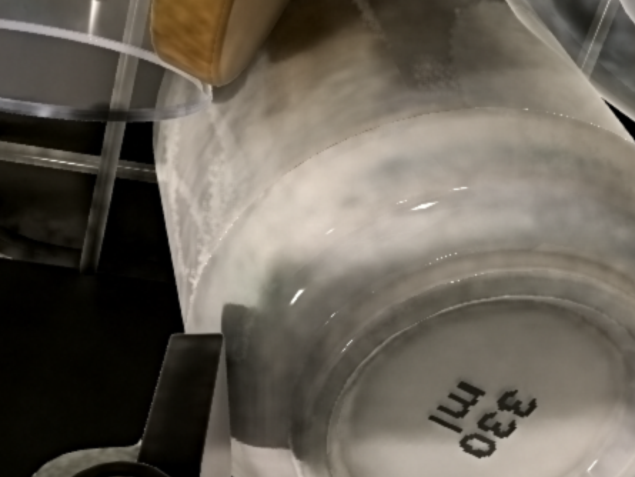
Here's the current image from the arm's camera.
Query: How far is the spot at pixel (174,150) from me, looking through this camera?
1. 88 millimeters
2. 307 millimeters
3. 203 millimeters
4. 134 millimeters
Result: 3
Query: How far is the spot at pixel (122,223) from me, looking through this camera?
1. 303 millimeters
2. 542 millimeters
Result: 1
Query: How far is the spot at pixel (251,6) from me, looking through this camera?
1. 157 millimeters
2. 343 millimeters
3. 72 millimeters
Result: 1
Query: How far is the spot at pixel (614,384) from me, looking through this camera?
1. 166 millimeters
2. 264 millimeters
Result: 1
